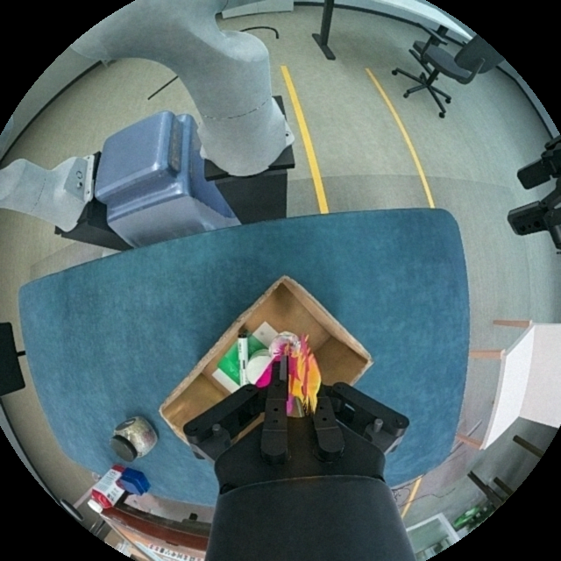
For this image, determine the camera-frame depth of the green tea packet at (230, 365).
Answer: Approximately 34.7 centimeters
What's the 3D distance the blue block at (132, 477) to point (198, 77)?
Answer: Approximately 84.1 centimeters
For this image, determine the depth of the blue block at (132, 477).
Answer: Approximately 32.0 centimeters
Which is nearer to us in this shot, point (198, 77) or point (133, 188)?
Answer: Point (198, 77)
